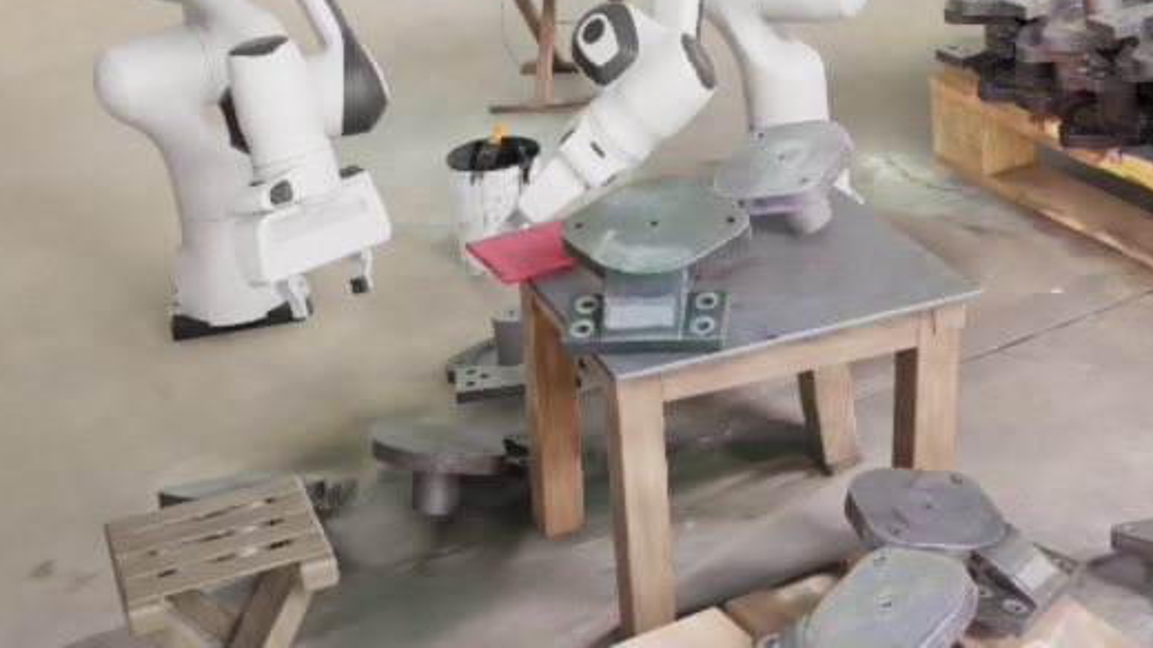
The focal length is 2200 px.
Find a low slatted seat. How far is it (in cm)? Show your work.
Location: (293, 584)
Opposite edges: (122, 603), (331, 550)
Size in the image = sqrt((331 - 122)^2 + (603 - 550)^2) = 216 px
Real size ≈ 17.1 cm
Depth = focal length * real size / size in the image = 2200 * 17.1 / 216 = 174.2 cm
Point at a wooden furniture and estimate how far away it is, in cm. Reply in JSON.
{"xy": [874, 285], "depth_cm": 203.7}
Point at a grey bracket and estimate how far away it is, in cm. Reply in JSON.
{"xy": [646, 227], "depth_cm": 201.5}
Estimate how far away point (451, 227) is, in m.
3.142
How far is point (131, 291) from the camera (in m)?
3.036
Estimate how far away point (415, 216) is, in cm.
319.7
